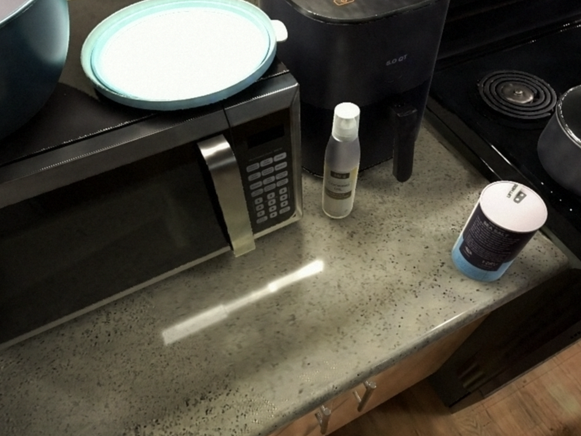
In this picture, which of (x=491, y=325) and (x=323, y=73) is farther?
(x=491, y=325)

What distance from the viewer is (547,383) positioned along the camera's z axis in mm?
1312

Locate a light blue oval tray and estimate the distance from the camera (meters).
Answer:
[204, 53], 0.492 meters

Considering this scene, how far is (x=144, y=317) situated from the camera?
0.59 metres

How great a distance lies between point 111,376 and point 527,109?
83.0 centimetres

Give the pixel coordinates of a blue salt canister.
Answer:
(483, 246)

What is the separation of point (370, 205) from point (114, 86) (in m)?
0.43

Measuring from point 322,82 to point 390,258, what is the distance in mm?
290

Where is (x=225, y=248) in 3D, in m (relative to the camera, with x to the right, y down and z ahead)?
(-0.097, 0.046, 0.611)

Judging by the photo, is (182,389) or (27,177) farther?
(182,389)

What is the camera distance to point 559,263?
24.46 inches

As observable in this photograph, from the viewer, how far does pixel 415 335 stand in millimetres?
560

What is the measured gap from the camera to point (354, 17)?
51.4cm

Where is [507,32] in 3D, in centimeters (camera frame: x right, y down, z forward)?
(47.4, -40.5, 87.2)

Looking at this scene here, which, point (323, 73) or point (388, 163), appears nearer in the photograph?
point (323, 73)

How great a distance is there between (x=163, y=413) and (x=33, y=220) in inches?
11.16

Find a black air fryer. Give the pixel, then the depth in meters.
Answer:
[390, 116], 0.622 meters

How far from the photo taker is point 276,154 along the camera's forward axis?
0.51 metres

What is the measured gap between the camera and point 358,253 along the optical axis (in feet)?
2.12

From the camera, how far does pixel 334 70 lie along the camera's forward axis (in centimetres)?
56.7
